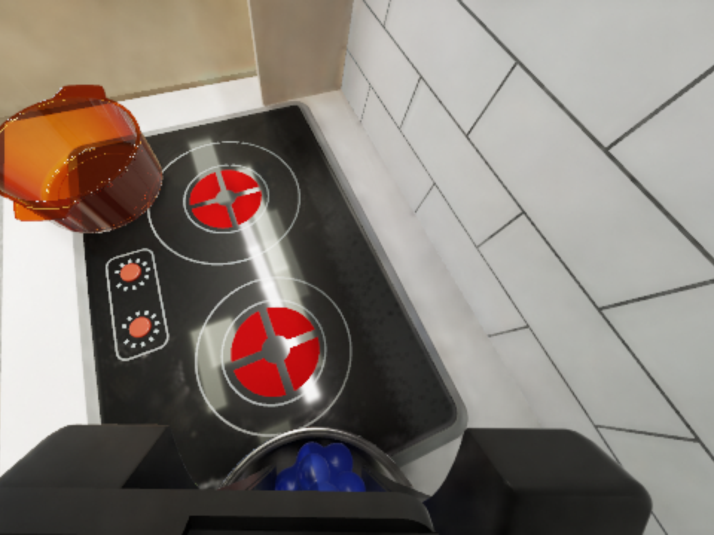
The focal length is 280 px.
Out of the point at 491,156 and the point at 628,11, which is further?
the point at 491,156

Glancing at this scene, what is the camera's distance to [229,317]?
6.24 inches

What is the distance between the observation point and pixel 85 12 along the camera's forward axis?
160 mm

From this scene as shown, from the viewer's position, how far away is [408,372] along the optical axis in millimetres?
170

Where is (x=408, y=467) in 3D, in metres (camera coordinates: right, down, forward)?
(0.024, 0.108, 0.155)

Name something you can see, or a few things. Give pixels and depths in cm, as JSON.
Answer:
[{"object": "clear amber toy casserole", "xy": [64, 165], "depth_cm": 16.9}]

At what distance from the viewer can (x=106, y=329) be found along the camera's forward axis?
14.0cm

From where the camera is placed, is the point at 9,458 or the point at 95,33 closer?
the point at 9,458

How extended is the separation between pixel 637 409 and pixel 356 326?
0.402 feet

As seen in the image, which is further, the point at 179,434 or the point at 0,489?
the point at 179,434

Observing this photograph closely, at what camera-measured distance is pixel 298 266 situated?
180 millimetres

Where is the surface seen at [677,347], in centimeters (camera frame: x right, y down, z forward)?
(10.5, 2.7, 11.3)

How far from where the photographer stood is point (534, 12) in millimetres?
113

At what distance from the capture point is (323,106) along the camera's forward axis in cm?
24.8

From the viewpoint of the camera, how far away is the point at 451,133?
16.5 centimetres

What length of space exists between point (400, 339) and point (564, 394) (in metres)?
0.082
